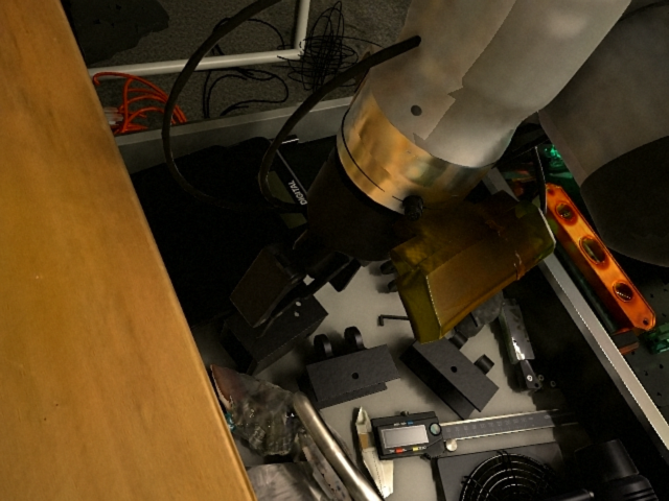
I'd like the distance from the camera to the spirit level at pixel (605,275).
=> about 28.2 in
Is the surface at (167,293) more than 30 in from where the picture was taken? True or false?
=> false
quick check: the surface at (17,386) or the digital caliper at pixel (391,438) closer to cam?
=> the surface at (17,386)
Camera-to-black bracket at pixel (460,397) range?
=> about 22.0 in
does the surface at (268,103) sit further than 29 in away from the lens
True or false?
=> true
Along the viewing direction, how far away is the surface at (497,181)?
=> about 24.0 in
